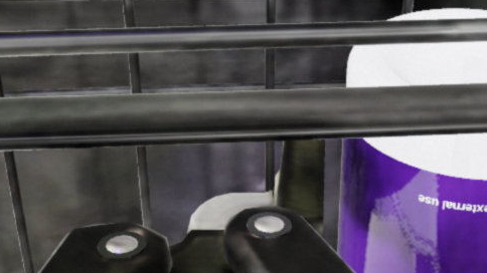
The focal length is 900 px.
Q: find the forward offset of the spot at [261, 55] from the fingertips along the gripper's axis
No need to be exact.
A: 5 centimeters
Q: What left-right and up-down translation of the end effector aligns it with the spot at [54, 94], leaving depth alone? No need to be exact.
A: 9 centimeters left and 0 centimeters up
Q: Could you work out how far sideways the hand must move to line up with the spot at [261, 55]? No need to be exact.
A: 5 centimeters left
Q: Please estimate how far the spot at [54, 94] lies ahead of the gripper tips along its pointing axis. No need to be exact.
A: 2 centimeters
